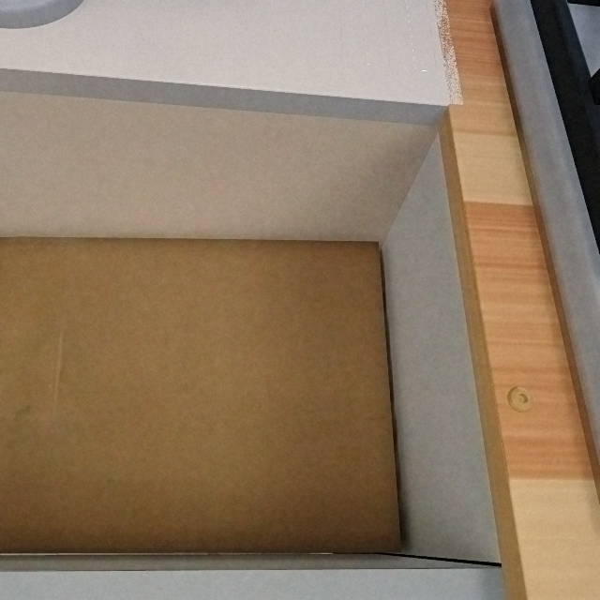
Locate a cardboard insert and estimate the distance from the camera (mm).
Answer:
[243,440], 230 mm

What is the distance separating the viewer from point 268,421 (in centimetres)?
23.3

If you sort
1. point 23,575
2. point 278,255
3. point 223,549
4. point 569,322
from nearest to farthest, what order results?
point 23,575 < point 569,322 < point 223,549 < point 278,255

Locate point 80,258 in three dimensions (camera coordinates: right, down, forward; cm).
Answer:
(-11.2, -2.1, 26.6)

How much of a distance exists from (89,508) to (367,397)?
12.8cm

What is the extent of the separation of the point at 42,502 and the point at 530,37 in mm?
265

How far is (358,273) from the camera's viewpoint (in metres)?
0.27

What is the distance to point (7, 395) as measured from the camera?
0.772 ft

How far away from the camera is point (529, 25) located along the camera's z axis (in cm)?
19.4

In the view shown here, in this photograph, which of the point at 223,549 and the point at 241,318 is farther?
the point at 241,318

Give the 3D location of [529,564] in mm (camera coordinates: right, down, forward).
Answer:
(56, 65, 127)

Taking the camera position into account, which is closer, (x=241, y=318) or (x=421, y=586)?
(x=421, y=586)

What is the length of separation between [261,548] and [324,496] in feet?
0.11

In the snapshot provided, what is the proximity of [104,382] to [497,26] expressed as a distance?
0.738 feet

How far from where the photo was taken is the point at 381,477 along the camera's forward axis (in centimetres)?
22.5

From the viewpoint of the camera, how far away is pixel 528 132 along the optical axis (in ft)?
0.59

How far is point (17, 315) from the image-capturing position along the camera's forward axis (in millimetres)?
252

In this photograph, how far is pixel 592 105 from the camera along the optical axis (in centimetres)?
16.5
